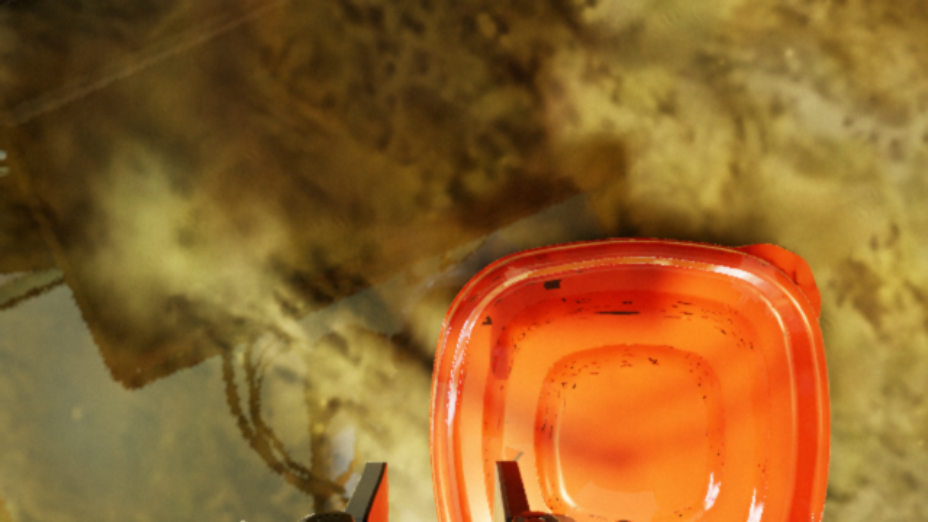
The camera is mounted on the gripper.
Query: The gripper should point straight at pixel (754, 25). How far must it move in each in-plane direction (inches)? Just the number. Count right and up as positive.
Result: [+4.8, +6.4]
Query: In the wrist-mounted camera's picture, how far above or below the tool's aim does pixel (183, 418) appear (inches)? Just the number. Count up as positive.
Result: +0.2
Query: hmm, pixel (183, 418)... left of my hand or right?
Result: left
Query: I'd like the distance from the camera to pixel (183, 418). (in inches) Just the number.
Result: 8.8
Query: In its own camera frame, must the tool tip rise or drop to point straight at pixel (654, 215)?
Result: up
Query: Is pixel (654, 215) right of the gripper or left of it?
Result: right
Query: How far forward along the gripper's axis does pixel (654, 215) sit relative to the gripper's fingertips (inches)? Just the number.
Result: 2.1
